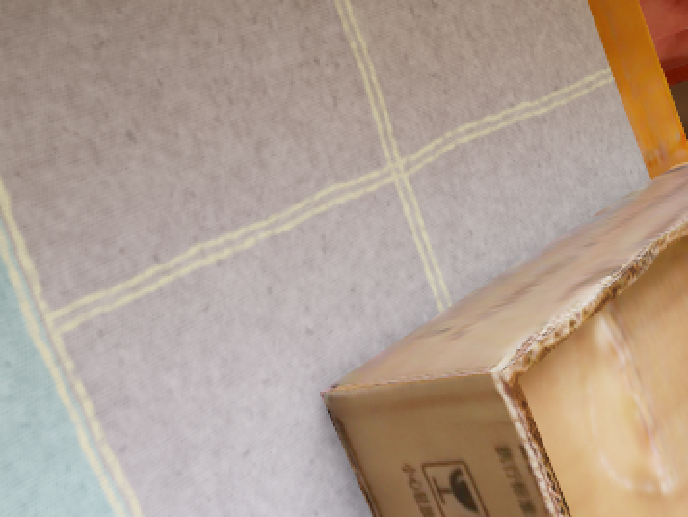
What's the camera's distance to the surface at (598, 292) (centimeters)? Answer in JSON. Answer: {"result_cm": 35.3}
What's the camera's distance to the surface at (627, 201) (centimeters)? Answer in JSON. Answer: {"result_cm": 48.6}
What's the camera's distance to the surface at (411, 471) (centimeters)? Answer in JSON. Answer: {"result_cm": 35.5}
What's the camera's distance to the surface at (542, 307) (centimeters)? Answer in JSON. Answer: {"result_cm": 36.2}
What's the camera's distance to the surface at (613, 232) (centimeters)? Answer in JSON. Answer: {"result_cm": 43.0}
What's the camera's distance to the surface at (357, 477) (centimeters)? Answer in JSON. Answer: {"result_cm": 37.3}
